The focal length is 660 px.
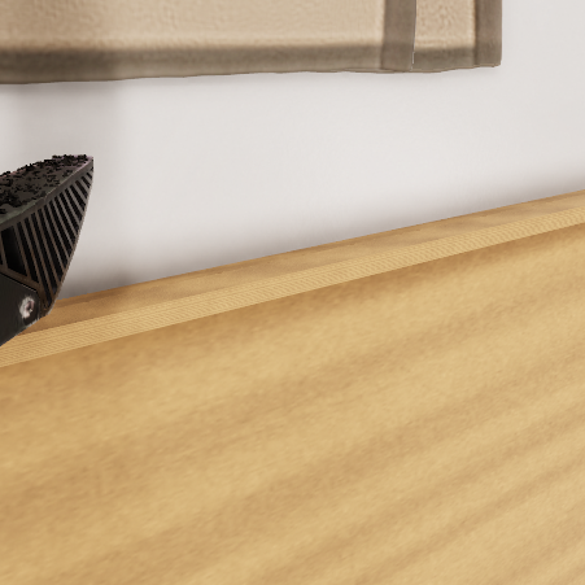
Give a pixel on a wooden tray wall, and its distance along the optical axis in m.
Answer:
(122, 313), 0.218 m

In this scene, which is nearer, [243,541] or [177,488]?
[177,488]

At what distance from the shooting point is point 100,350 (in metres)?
0.236

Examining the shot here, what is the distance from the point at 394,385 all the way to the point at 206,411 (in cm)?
8.7

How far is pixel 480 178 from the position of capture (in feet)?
1.005

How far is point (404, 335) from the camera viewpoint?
29.9 cm

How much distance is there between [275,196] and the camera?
25.9 cm

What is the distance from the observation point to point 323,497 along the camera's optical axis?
11.85 inches

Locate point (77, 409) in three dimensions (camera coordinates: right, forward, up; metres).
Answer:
(-0.071, 0.239, -0.036)

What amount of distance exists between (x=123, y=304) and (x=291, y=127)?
9.1cm

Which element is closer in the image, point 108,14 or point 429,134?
point 108,14

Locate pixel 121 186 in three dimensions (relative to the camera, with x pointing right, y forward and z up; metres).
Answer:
(-0.059, 0.230, 0.038)

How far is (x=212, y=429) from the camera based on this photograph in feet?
0.872

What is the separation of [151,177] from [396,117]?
10.9cm

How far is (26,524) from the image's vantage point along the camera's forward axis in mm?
243

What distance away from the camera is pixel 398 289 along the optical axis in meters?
0.290

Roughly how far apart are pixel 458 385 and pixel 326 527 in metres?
0.085

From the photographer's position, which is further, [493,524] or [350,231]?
[493,524]
